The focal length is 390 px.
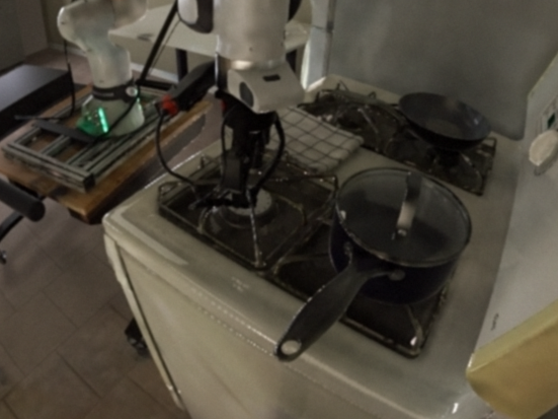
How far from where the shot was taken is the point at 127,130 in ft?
3.321

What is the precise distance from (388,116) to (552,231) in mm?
575

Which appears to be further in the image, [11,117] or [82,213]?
[11,117]

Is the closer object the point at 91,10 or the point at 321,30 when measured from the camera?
the point at 91,10

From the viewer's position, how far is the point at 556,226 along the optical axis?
0.280 meters

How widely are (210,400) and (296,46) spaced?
63.19 inches

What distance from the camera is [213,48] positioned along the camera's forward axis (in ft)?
5.575

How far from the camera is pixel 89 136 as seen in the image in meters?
1.022

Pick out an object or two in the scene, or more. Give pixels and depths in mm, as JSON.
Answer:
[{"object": "frying pan", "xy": [427, 105], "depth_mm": 828}, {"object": "grate", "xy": [200, 228], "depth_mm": 545}, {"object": "black saucepan", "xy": [400, 281], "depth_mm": 396}]

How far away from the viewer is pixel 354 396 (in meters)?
0.398

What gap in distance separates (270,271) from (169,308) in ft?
0.621

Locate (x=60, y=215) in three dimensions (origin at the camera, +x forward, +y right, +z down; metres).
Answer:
(1.874, -1.184, 0.035)

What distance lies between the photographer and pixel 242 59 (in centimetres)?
42.3

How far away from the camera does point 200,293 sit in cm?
48.0

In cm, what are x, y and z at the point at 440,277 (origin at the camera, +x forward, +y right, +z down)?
(40.1, 17.8, 7.6)

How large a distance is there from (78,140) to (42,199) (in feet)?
3.294

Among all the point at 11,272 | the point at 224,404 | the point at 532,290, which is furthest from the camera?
the point at 11,272

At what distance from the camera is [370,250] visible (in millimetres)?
388
